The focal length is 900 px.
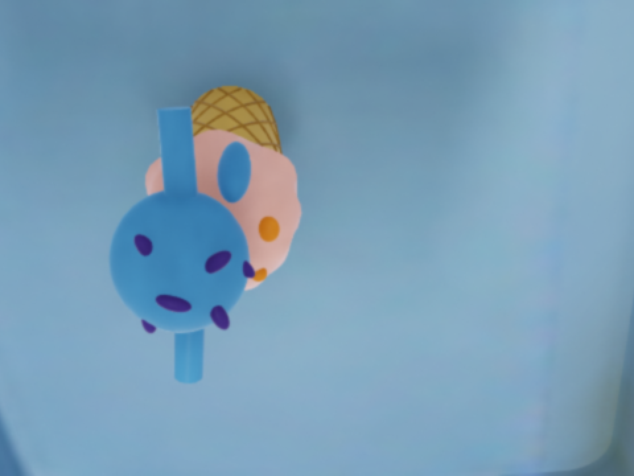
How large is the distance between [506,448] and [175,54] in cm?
15.2

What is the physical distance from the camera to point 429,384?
247 mm

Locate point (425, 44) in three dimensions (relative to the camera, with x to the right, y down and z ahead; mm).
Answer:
(23, -40, 188)

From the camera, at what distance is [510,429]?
0.258 m

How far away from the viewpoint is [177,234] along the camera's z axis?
14.1 cm

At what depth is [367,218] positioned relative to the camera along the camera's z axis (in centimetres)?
21.3

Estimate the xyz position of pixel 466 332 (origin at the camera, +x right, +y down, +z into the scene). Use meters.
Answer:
(0.039, 0.025, 0.236)

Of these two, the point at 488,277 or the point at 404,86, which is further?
the point at 488,277

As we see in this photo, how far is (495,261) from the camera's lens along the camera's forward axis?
222 mm

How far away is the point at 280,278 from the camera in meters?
0.223

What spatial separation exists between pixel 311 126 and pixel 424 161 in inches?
1.09

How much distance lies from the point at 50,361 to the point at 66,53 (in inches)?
3.56

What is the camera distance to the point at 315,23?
184mm

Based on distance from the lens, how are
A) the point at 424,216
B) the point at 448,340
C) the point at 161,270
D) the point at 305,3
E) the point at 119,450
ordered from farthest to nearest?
the point at 119,450, the point at 448,340, the point at 424,216, the point at 305,3, the point at 161,270

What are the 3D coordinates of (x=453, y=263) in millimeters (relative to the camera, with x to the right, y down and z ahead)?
(34, 6, 222)

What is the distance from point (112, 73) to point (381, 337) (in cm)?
9.8

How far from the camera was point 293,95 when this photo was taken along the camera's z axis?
0.194 meters

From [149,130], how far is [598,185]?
104 millimetres

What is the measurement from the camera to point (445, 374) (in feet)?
0.803

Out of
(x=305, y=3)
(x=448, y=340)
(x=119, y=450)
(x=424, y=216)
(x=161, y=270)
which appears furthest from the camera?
(x=119, y=450)

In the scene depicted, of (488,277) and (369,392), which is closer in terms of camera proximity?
(488,277)

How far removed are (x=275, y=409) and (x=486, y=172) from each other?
0.092 meters

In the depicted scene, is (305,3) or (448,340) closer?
(305,3)
